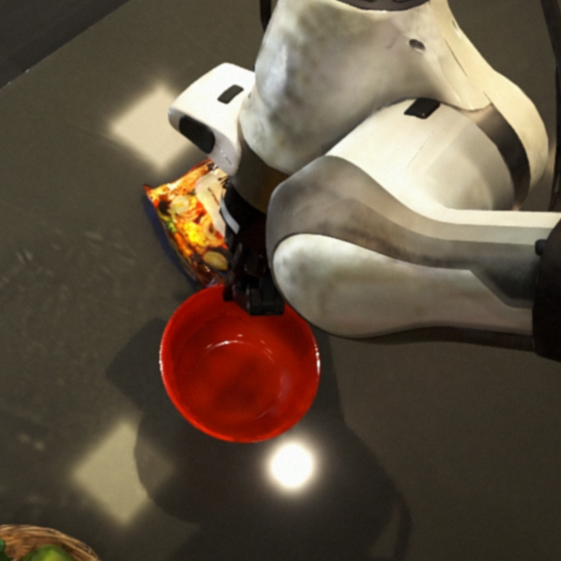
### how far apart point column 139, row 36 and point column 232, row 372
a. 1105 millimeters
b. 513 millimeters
b

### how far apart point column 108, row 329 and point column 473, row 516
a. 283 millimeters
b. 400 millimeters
b

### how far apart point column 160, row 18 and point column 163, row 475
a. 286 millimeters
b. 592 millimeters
b

